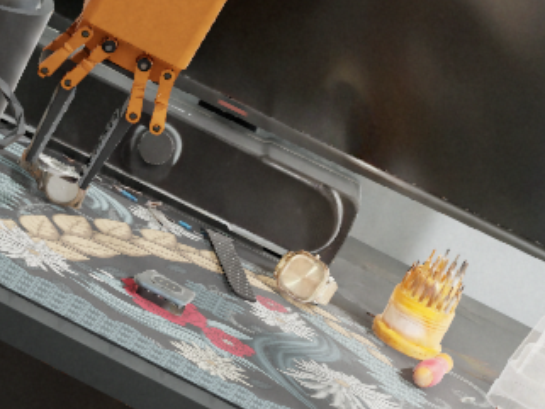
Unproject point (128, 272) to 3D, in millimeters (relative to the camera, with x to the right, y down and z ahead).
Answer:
(-105, 49, 3007)

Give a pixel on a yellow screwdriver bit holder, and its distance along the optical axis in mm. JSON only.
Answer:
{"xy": [420, 302], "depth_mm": 3141}

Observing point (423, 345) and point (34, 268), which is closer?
point (34, 268)

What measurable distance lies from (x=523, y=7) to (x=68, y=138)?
1.203 ft

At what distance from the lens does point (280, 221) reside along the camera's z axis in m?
3.219

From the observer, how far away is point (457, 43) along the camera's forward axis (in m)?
3.216

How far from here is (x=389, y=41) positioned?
3216 millimetres

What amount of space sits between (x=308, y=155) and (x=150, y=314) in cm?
36.2

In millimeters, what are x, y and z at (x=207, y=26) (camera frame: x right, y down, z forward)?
(-46, -126, 2924)

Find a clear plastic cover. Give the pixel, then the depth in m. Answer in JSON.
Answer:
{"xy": [515, 392], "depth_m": 3.120}

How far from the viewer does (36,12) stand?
8.361 ft

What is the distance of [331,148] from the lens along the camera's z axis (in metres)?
3.237

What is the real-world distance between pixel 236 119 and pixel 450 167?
191 mm

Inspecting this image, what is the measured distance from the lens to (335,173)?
127.85 inches

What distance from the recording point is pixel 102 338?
2.844 meters

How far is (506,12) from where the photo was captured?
3210 mm

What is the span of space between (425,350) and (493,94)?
0.220 metres
